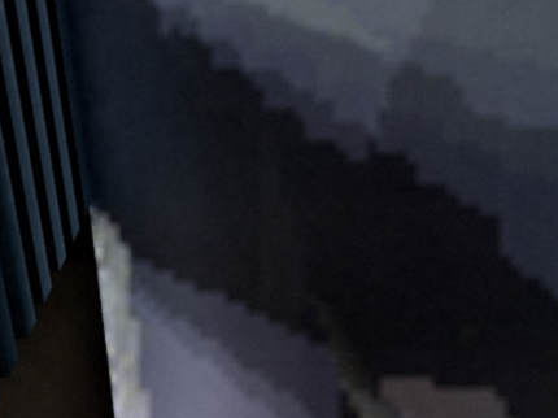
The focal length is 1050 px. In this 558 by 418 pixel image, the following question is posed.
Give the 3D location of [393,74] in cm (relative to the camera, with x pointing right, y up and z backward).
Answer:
(0.9, 1.0, -7.7)

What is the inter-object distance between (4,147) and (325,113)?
0.024m

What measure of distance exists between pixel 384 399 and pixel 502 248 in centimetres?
1.9

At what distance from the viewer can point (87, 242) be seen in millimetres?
107

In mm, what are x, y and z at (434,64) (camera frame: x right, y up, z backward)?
(11, 11, -76)

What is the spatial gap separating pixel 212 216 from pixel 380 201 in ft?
0.046

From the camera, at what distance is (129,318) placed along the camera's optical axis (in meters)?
0.094

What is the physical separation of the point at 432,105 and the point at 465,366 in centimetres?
2.4

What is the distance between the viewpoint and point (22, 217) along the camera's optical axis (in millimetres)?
75

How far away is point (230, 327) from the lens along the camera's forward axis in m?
0.092

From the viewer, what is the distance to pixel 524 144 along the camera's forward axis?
0.257 ft

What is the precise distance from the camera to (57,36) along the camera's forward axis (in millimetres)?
80

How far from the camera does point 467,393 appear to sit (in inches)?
3.57

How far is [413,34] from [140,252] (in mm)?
31

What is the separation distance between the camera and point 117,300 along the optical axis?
0.308 ft

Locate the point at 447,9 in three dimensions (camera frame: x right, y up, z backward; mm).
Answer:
(12, 14, -74)

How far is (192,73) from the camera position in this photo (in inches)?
3.18

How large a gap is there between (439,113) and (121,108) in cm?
2.5
